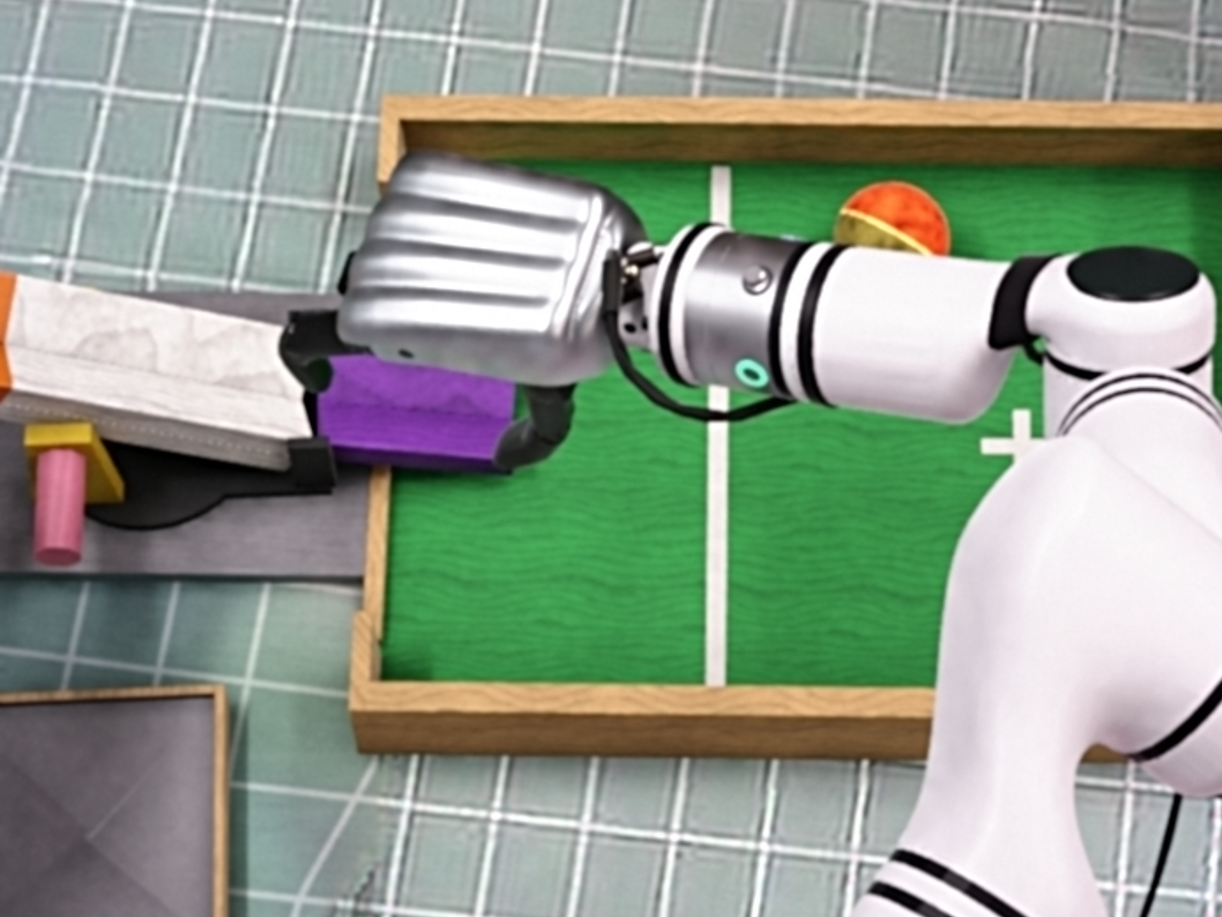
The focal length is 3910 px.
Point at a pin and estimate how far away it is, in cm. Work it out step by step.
Location: (60, 551)
Edge pixels: (57, 566), (61, 449)
Span in the image = sqrt((61 - 57)^2 + (566 - 449)^2) = 117 px
Real span: about 5.0 cm
Depth = focal length * real span / span in the image = 3910 * 5.0 / 117 = 167.1 cm
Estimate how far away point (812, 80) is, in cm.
183.5
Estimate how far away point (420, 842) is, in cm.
167.1
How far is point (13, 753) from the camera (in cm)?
167.8
